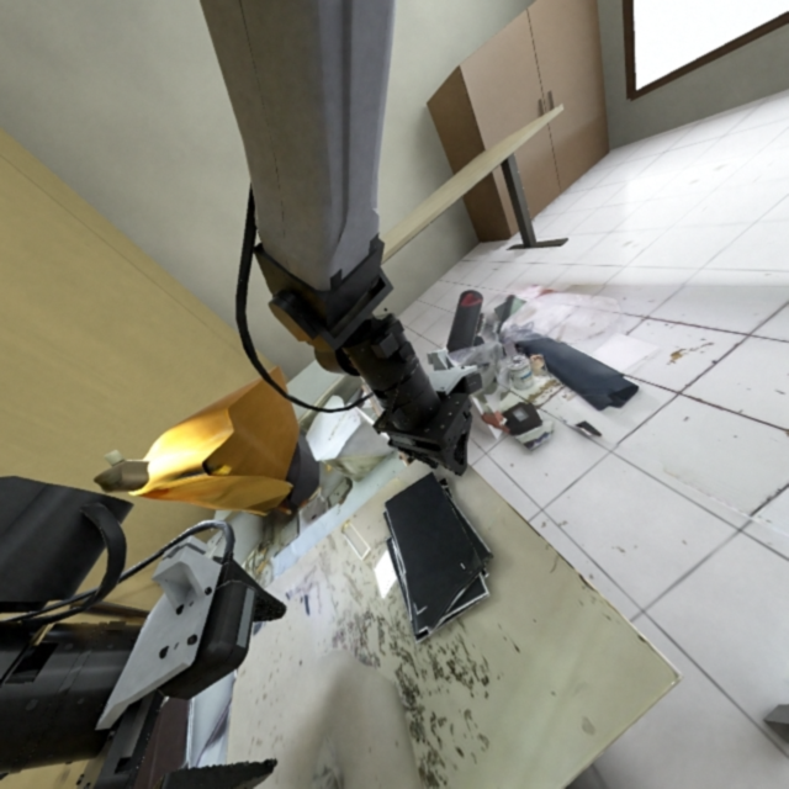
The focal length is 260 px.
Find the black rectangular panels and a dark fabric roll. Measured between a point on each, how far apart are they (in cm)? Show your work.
Black rectangular panels: at (434, 555), depth ≈ 26.4 cm
Dark fabric roll: at (556, 358), depth ≈ 118.0 cm
Offset in the image plane ≈ 77.5 cm
Depth offset = 118.0 - 26.4 = 91.6 cm
Distance = √(offset in the image plane² + depth offset²) = √(77.5² + 91.6²) = 120.0 cm
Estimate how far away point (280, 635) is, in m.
0.311
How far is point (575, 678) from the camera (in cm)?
17.6
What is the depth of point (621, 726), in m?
0.155
